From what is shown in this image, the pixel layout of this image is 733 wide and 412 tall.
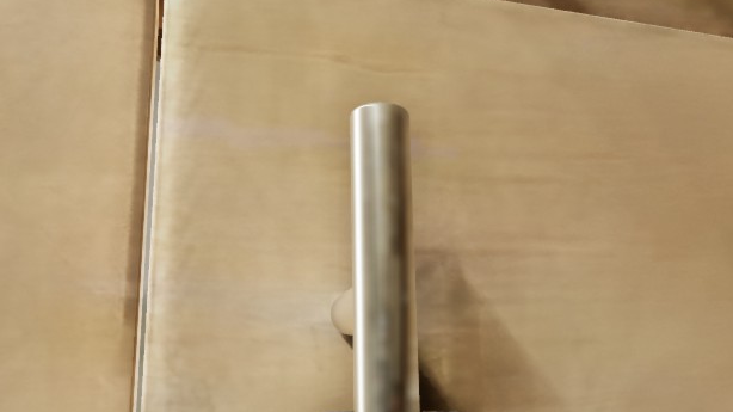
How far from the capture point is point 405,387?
0.423 feet

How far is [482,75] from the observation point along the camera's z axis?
19.0 centimetres

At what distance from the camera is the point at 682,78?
0.682 feet

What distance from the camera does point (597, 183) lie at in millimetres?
191

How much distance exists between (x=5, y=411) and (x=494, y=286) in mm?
109

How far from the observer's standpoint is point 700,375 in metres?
0.183

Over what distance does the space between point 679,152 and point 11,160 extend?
169 mm

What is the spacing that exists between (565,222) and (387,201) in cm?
6.7

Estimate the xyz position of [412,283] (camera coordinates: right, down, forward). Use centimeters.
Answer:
(0.9, 1.4, 13.6)

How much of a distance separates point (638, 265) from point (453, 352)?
0.058 meters

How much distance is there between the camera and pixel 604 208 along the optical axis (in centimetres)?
18.9

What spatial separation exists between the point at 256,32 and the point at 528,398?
10.7 cm

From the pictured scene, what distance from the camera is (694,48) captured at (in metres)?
0.212

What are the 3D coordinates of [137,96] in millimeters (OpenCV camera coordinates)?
(-54, -26, 180)

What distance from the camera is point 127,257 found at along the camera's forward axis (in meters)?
0.170

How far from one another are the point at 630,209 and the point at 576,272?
0.026 metres

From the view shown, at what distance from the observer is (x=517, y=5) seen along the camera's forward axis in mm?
199

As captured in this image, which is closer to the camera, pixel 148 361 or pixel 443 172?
pixel 148 361

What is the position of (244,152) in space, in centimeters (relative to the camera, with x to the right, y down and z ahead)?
(-2.7, -1.2, 16.8)

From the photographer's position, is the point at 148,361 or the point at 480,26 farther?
the point at 480,26

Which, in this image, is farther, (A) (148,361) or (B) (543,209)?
(B) (543,209)
